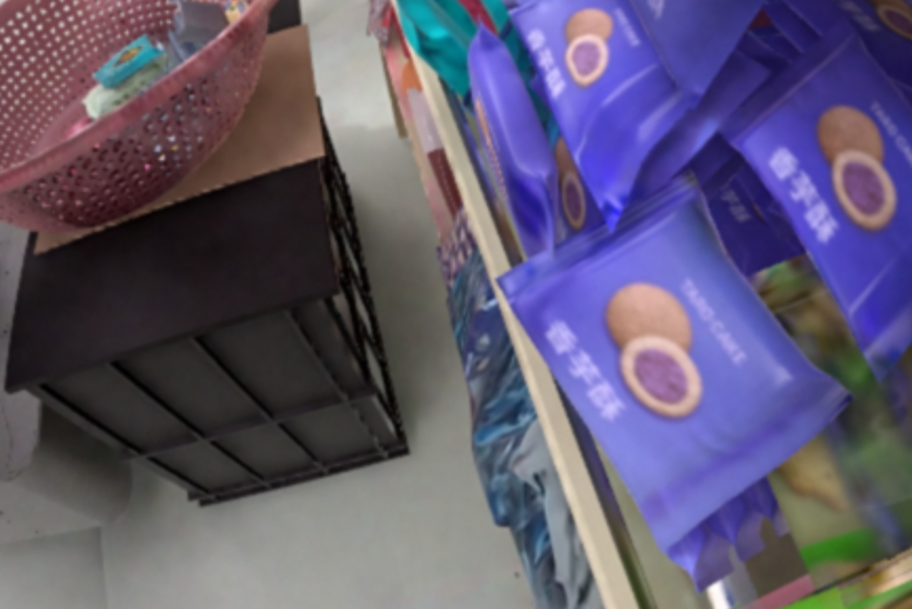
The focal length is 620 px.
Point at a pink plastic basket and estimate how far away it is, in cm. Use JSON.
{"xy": [57, 207], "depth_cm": 36.5}
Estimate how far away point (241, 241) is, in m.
0.445
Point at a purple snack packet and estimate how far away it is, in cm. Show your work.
Location: (664, 308)
Opposite edges: (580, 414), (763, 301)
Size in pixels = √((763 - 580)² + (414 - 301)²) = 215 px
Real size ≈ 5.5 cm
Depth = focal length · real size / size in pixels = 620 · 5.5 / 215 = 15.9 cm
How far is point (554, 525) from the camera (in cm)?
34.7
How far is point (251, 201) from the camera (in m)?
0.467
